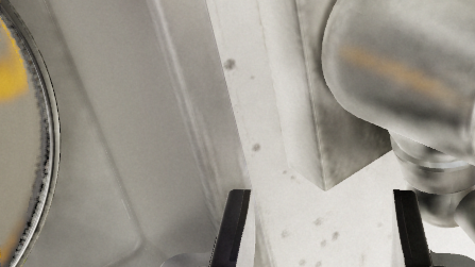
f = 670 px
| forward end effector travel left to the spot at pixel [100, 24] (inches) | 0.7 |
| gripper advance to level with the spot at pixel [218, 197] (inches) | 0.2 |
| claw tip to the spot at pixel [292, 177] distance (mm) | 28 |
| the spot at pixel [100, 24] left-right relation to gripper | left |
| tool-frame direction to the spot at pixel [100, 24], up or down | up |
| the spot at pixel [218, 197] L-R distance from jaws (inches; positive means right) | -1.2 |
